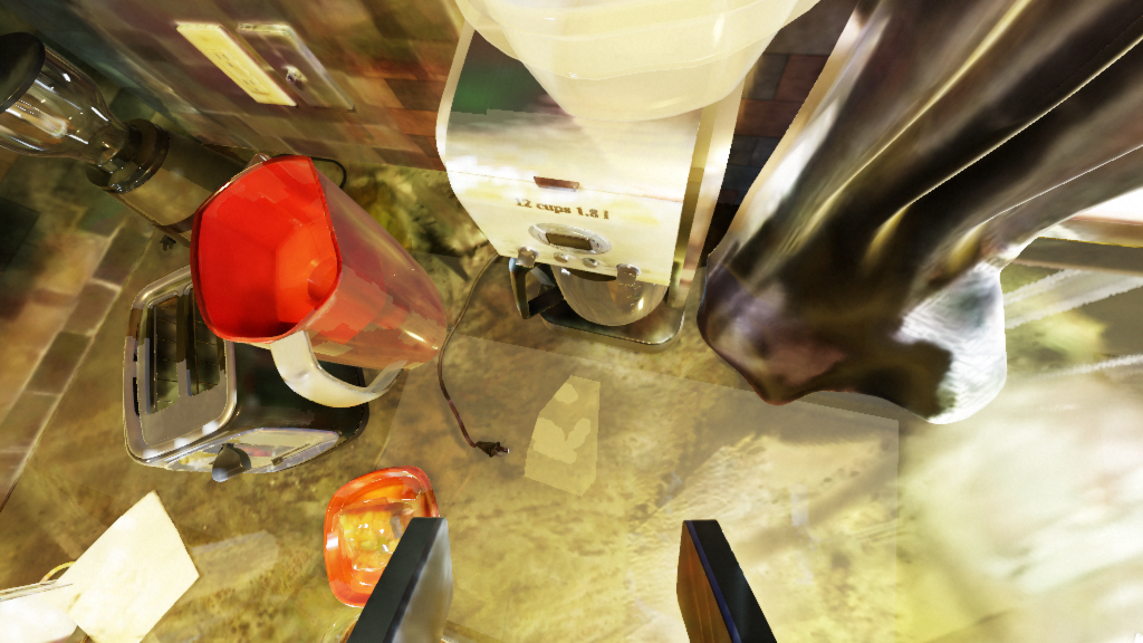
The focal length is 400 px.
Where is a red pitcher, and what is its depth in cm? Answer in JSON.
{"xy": [371, 307], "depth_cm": 40.7}
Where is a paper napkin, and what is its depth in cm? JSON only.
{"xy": [136, 582], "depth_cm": 55.7}
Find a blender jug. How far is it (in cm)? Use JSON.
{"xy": [61, 102], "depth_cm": 48.9}
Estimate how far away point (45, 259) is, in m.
0.636
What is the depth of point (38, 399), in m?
0.655
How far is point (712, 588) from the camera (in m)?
0.066
